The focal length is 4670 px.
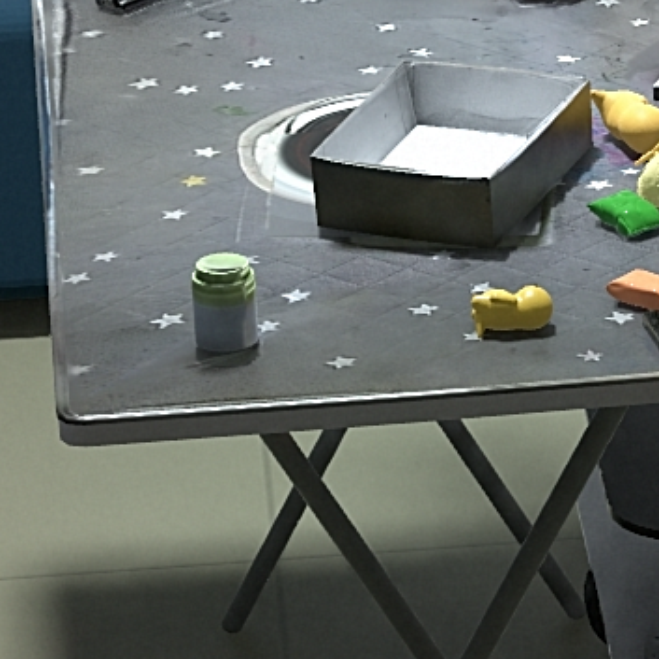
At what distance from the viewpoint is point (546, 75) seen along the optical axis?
449.4 cm

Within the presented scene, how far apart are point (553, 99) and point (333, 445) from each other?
73.3 cm

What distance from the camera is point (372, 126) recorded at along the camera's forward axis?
14.649ft

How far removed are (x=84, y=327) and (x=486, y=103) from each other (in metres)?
0.564

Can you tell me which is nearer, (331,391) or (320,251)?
(331,391)

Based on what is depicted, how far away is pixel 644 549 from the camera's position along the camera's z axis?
484.8cm

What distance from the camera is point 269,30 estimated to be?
483.8 cm

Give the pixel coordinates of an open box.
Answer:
[419, 150]

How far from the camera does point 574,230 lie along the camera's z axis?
4.313 metres

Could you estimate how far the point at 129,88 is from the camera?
4.705 metres

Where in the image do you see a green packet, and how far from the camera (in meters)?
(624, 208), 4.293 meters

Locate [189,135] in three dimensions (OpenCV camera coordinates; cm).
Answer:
(-13.7, -19.0, 458.0)

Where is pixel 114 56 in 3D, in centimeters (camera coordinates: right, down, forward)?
(-22.0, -27.9, 479.0)

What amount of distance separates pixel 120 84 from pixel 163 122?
0.389 feet

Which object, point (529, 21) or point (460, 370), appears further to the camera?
point (529, 21)

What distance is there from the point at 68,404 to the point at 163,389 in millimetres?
84

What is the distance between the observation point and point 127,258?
4.305 meters

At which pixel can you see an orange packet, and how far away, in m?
(633,290), 4.134 m

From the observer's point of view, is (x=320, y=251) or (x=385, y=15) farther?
(x=385, y=15)

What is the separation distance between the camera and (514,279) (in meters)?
4.217
